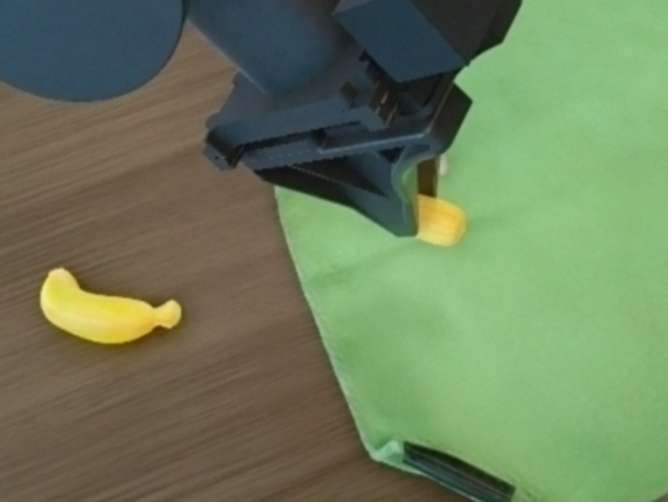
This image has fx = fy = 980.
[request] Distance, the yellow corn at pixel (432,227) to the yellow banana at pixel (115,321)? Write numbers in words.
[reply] One hundred forty-three millimetres
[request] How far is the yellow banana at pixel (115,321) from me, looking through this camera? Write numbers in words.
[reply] Four hundred twenty-seven millimetres
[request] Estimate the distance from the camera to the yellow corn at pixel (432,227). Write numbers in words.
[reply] Three hundred ninety-six millimetres
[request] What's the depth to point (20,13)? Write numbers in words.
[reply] Two hundred twenty millimetres
